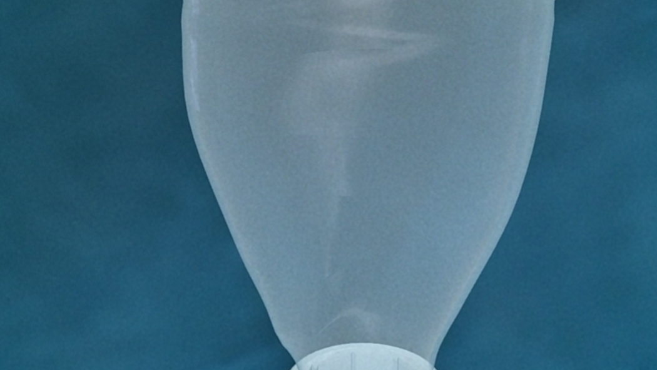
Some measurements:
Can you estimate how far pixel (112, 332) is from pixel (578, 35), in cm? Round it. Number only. 13
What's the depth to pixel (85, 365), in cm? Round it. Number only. 23
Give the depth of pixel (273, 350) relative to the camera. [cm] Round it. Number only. 23
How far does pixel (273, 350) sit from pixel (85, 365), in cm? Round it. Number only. 5
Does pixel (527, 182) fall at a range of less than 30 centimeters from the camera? yes
